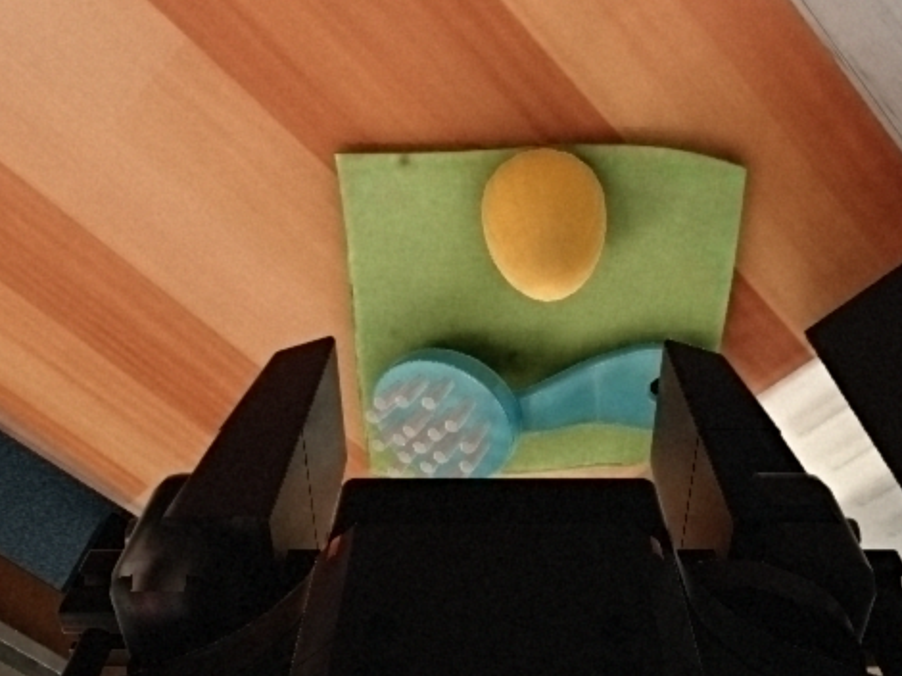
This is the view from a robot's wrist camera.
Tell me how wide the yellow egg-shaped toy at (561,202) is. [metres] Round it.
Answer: 0.03 m
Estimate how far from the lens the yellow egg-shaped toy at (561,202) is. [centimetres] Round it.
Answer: 20 cm
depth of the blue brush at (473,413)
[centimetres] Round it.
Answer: 23 cm
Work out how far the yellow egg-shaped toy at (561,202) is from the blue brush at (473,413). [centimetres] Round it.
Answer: 7 cm
